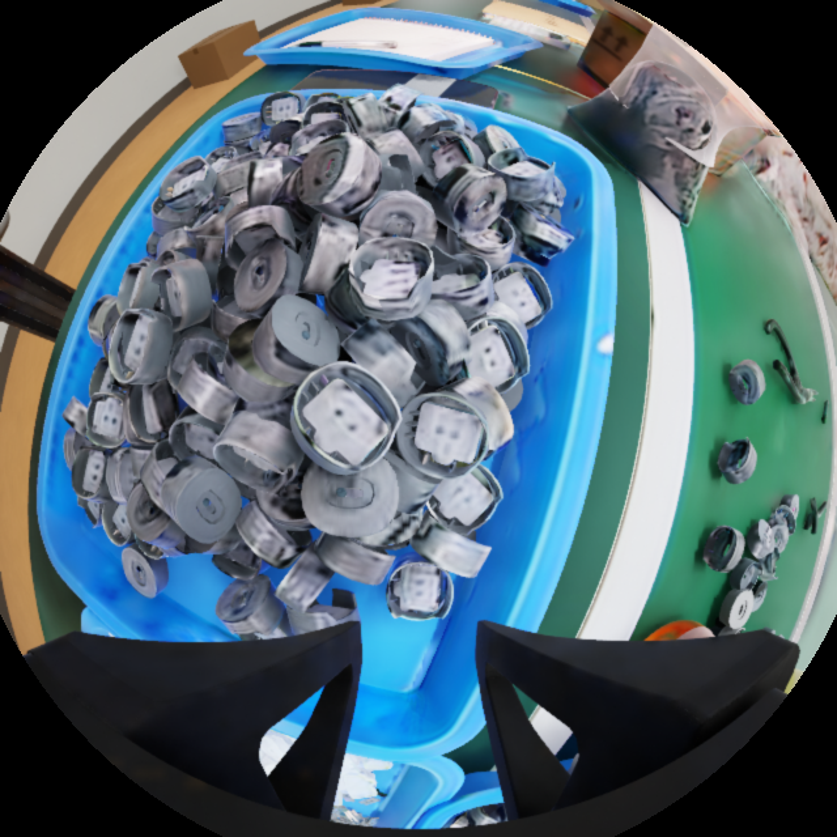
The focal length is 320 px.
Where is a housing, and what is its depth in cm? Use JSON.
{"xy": [345, 399], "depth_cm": 8.4}
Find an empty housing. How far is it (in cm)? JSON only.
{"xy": [714, 560], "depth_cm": 12.2}
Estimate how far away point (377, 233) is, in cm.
9.1
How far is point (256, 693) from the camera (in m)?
0.02
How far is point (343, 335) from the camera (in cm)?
10.2
